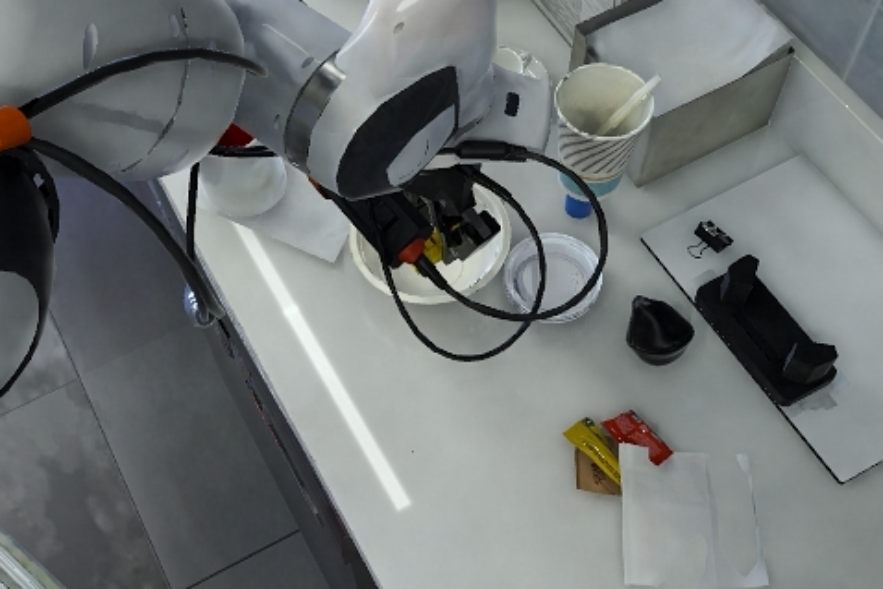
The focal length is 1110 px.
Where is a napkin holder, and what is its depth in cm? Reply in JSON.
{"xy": [693, 135], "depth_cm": 110.3}
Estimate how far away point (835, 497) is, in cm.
95.7
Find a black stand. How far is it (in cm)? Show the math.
Pixel: (765, 344)
Endpoints: (724, 275), (818, 390)
Apparent span = √((818 - 724)² + (390 - 275)²) = 149 px
Physical span ≈ 13.1 cm
Distance = focal length × physical span / apparent span = 1110 × 13.1 / 149 = 97.6 cm
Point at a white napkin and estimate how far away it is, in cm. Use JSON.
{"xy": [669, 523], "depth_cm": 95.1}
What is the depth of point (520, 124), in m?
0.815
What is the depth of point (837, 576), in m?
0.923
